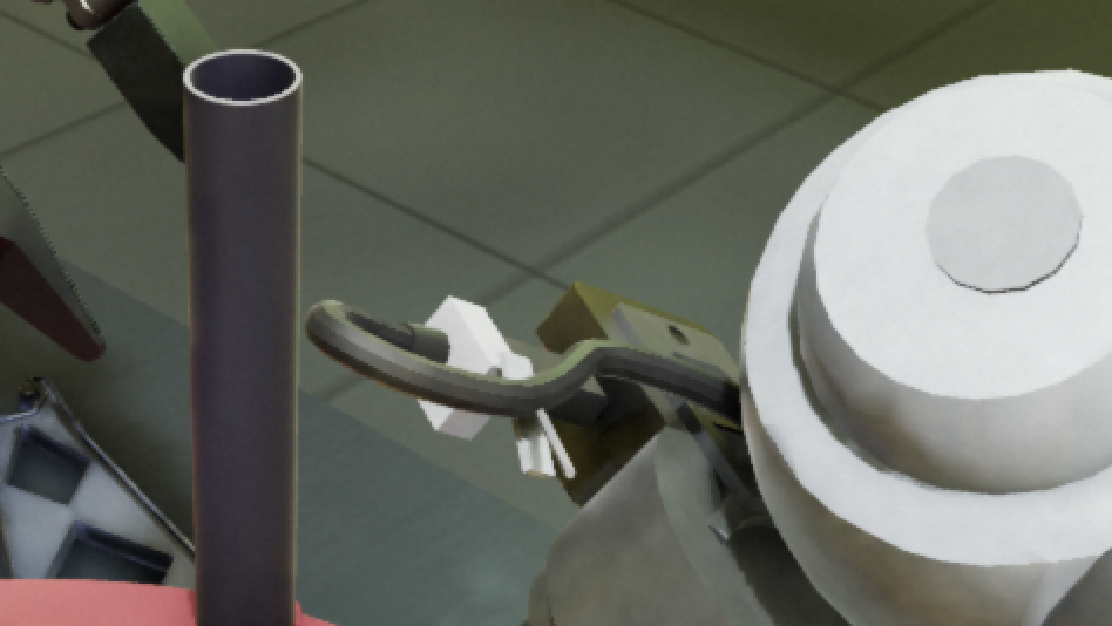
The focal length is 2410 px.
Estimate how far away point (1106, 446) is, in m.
0.330
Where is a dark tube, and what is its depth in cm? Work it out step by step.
Location: (242, 570)
Opposite edges: (190, 350), (297, 350)
Size in the image = 297 − 190 = 107 px
True size ≈ 2.3 cm
Distance = focal length × true size / size in the image = 2410 × 2.3 / 107 = 51.8 cm
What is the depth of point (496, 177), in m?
2.115
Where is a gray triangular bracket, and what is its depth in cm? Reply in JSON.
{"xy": [146, 533], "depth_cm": 68.0}
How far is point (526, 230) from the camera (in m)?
2.039
